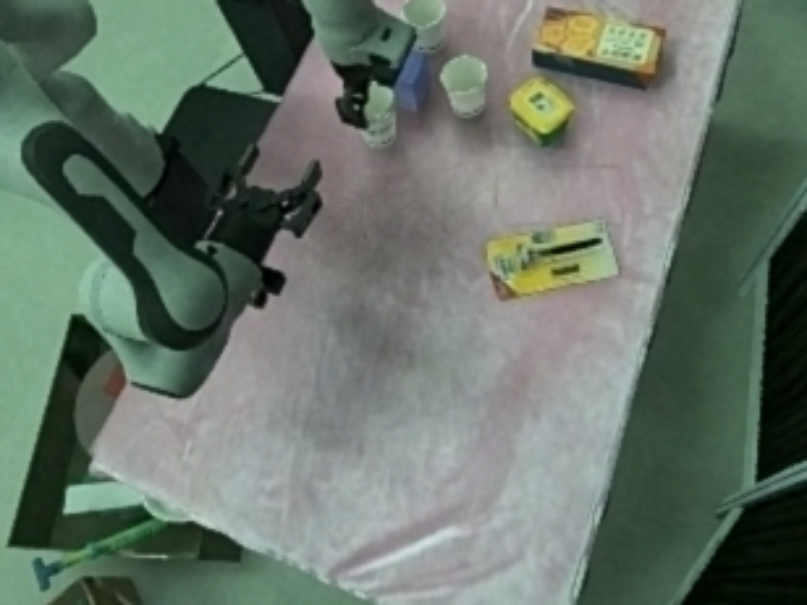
Report the longest visible dimension of the yellow blister card @ x=514, y=276. Give it in metres. Just the number. 0.19
If you measured the orange biscuit box @ x=601, y=58 with a tape, what would you get along its longest side, in metres? Just the number. 0.20
Would a 0.21 m slot accommodate the orange biscuit box @ x=601, y=58 widthwise? yes
How distant is the white paper cup @ x=459, y=72 from the yellow blister card @ x=514, y=276, in metres? Just the number. 0.36
